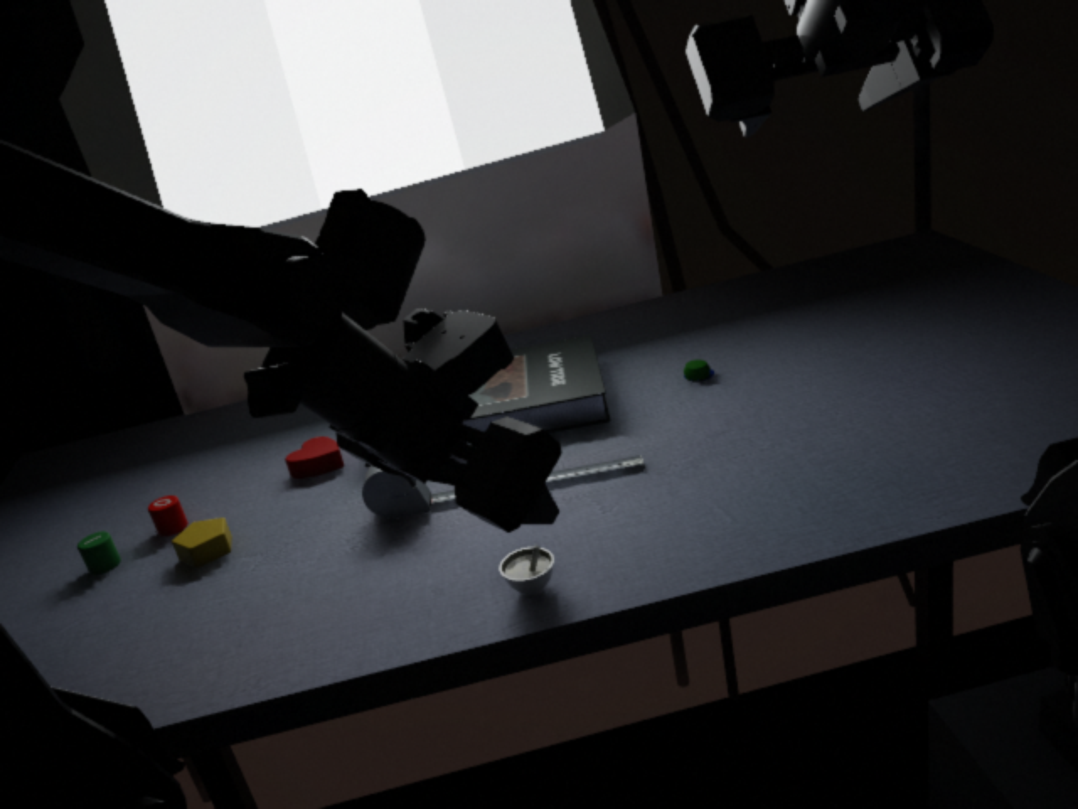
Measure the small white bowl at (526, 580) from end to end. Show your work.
Real size ≈ 3.6 cm
Edge pixels: (516, 589), (538, 546)
Size in pixels = √((538 - 516)² + (589 - 546)²) = 48 px
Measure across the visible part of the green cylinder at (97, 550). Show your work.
Real size ≈ 3.8 cm
Edge pixels: (89, 534), (108, 571)
Size in pixels = √((108 - 89)² + (571 - 534)²) = 42 px
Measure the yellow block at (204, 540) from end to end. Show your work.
Real size ≈ 4.8 cm
Edge pixels: (176, 554), (228, 530)
Size in pixels = √((228 - 176)² + (554 - 530)²) = 57 px
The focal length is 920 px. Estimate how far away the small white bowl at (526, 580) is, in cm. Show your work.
Depth = focal length · real size / size in pixels = 920 · 3.6 / 48 = 69.0 cm
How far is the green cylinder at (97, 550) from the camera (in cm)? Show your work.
Depth = focal length · real size / size in pixels = 920 · 3.8 / 42 = 83.2 cm
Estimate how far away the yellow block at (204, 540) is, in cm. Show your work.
Depth = focal length · real size / size in pixels = 920 · 4.8 / 57 = 77.5 cm
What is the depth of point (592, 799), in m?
1.427
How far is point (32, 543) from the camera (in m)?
0.908
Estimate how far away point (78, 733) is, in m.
0.367
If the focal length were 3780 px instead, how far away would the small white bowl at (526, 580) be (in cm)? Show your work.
Depth = focal length · real size / size in pixels = 3780 · 3.6 / 48 = 283.5 cm
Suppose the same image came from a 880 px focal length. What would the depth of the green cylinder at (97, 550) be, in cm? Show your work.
Depth = focal length · real size / size in pixels = 880 · 3.8 / 42 = 79.6 cm
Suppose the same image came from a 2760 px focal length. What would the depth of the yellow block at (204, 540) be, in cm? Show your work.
Depth = focal length · real size / size in pixels = 2760 · 4.8 / 57 = 232.4 cm
